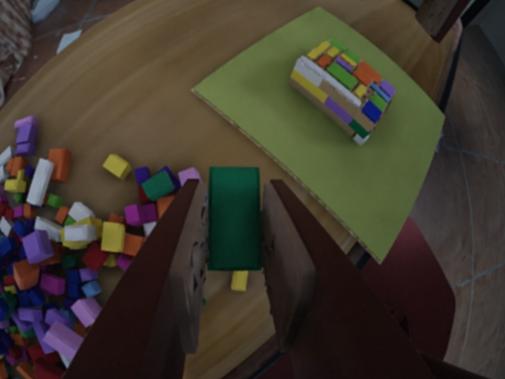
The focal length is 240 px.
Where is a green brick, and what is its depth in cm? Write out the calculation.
Pixel: (160, 189)
Edge pixels: (145, 194), (170, 179)
Span in the image = √((170 − 145)² + (194 − 179)²) = 29 px
Actual span ≈ 1.7 cm
Depth = focal length × actual span / span in the image = 240 × 1.7 / 29 = 14.1 cm
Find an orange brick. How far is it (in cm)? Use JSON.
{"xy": [60, 160], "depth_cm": 14.1}
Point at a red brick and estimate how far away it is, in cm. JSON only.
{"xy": [91, 261], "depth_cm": 12.3}
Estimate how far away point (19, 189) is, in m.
0.128
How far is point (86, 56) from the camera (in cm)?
17.8
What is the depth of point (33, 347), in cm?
10.9
